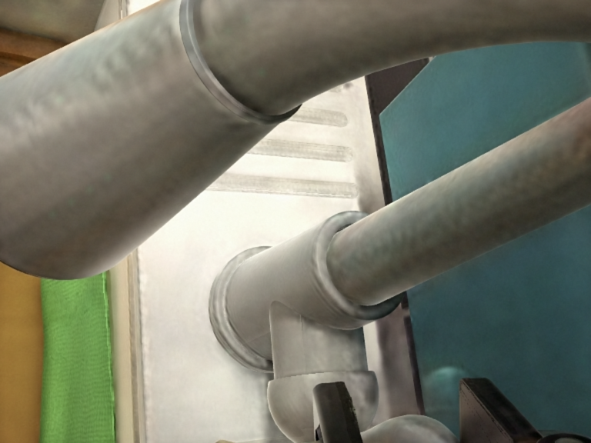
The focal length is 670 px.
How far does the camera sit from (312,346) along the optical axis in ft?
0.703

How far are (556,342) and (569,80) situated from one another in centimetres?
6.9

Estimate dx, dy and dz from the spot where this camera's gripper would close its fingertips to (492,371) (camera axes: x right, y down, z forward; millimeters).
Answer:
(33, -4, 37)

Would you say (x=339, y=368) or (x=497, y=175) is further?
(x=339, y=368)

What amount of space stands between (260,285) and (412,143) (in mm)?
75

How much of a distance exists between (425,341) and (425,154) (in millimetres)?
65

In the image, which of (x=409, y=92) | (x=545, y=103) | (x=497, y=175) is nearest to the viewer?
(x=497, y=175)

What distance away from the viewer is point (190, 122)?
0.085 meters

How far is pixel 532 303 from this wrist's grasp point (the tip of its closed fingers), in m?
0.053

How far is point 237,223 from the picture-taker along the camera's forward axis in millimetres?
282

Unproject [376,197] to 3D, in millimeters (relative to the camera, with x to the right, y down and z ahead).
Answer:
(39, -12, 319)

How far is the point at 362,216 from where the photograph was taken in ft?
0.711

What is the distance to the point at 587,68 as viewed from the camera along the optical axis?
170 millimetres

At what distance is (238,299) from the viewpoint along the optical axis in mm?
248

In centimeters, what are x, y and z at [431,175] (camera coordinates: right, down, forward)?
(4.7, -1.6, 23.3)

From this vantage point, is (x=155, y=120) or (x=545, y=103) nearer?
(x=155, y=120)

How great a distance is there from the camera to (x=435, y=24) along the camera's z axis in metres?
0.070

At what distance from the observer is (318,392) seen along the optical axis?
15.6 centimetres

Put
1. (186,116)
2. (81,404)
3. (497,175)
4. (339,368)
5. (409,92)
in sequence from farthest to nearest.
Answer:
(81,404), (409,92), (339,368), (497,175), (186,116)

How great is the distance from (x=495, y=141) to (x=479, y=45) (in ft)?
0.440

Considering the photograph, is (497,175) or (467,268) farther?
(467,268)

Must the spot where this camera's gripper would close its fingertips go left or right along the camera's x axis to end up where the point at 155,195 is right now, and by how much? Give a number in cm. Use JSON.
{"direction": "left", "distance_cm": 4.7}

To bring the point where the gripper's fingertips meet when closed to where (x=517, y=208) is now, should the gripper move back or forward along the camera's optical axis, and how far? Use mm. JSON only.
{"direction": "back", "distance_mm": 22}

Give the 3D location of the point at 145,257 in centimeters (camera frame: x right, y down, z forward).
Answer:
(-5.8, 1.4, 25.9)

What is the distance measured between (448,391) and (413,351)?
0.075 metres

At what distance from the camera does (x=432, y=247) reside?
16.6 centimetres
